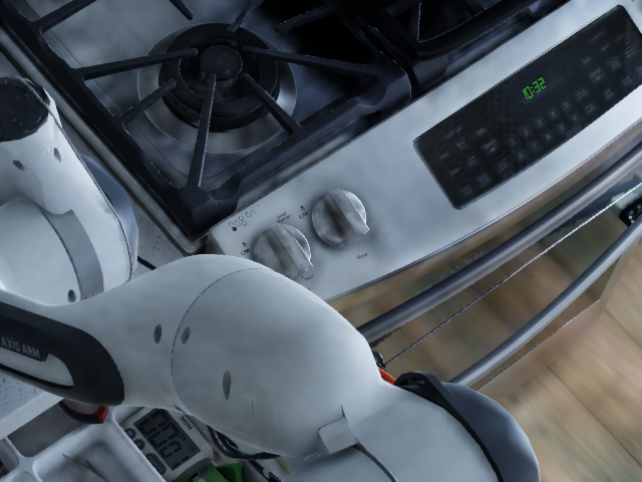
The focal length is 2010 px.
Prompt: What's the depth to the range knob at (341,219)?
Response: 188 cm

Prompt: Of the surface at (115,478) and the surface at (40,125), which lies nearer to the camera?
Response: the surface at (40,125)

Prompt: I need to know which of the surface at (636,217) and the surface at (99,153) is farther from the camera.
Response: the surface at (636,217)

Prompt: Need depth of the surface at (579,119) from the camera.
Response: 203 cm

